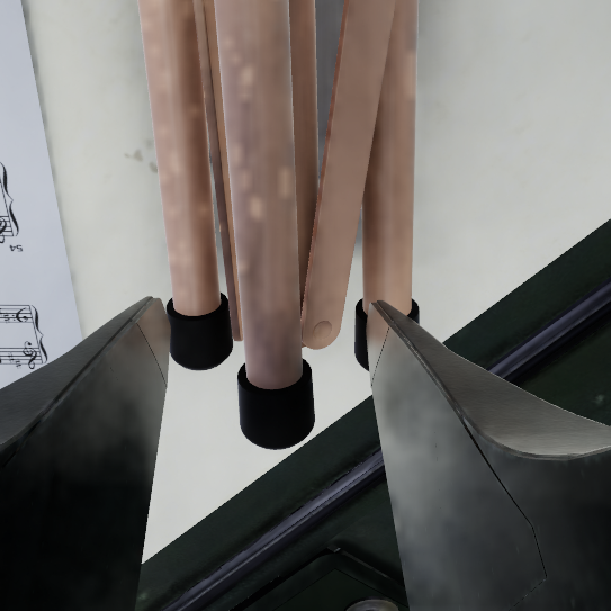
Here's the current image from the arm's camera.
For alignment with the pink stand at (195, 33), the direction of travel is left.
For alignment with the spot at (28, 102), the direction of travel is left.
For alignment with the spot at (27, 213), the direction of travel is left.
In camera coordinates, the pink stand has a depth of 15.8 cm.
